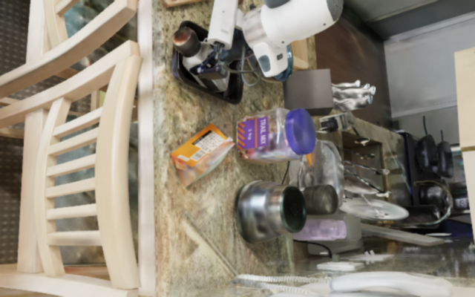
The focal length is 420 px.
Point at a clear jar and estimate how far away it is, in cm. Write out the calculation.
Location: (251, 133)
Opposite edges: (260, 112), (271, 163)
Size in the image = √((271 − 260)² + (163 − 112)²) = 52 px
Real size ≈ 13.7 cm
Distance from the camera = focal length × real size / size in the image = 420 × 13.7 / 52 = 110.7 cm
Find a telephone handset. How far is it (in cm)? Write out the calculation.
Location: (413, 281)
Opposite edges: (331, 279), (453, 286)
Size in the image = √((453 − 331)² + (286 − 279)²) = 122 px
Real size ≈ 20.2 cm
Distance from the camera = focal length × real size / size in the image = 420 × 20.2 / 122 = 69.5 cm
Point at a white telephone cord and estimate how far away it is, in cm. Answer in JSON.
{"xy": [249, 282], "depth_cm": 89.7}
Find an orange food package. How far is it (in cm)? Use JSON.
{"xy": [198, 160], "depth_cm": 89.7}
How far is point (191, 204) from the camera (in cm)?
91.2
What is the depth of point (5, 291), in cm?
116.1
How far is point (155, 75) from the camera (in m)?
0.90
